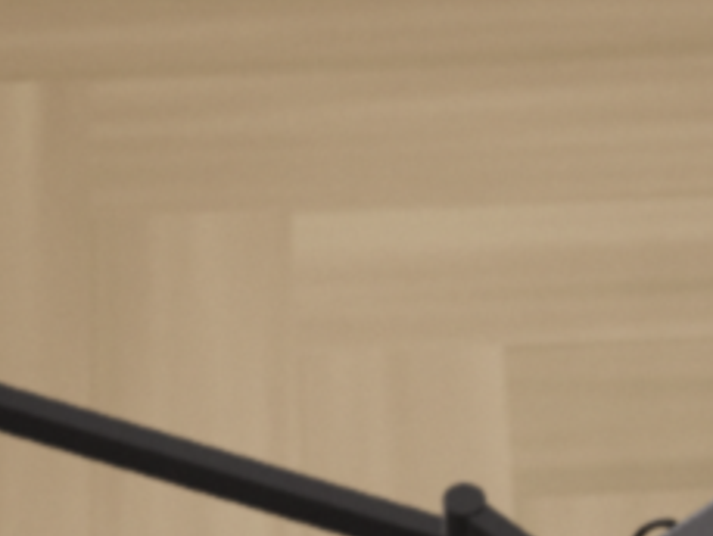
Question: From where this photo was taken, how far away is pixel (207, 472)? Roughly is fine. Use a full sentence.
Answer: Pixel (207, 472) appears at a camera distance of 3.7 meters.

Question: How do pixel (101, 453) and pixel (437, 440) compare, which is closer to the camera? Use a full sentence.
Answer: Between pixel (101, 453) and pixel (437, 440), the lens is nearest to pixel (101, 453).

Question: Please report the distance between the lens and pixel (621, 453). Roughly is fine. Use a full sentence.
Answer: Pixel (621, 453) has a depth from the camera of 5.2 meters.

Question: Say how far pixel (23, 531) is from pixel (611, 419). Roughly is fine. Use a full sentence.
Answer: Going straight from pixel (23, 531) to pixel (611, 419) covers 0.5 meters.

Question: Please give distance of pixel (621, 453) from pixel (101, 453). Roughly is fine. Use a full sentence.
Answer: The straight-line distance between pixel (621, 453) and pixel (101, 453) is 1.6 meters.

